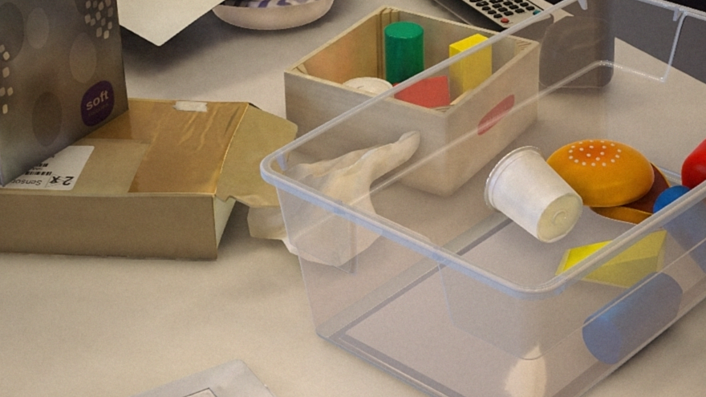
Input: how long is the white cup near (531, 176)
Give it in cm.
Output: around 6.3 centimeters
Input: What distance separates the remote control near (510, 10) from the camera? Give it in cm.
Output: around 128.3 centimeters
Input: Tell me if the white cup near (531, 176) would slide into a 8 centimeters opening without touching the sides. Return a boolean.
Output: true
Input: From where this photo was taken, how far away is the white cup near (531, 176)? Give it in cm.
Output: around 99.6 centimeters
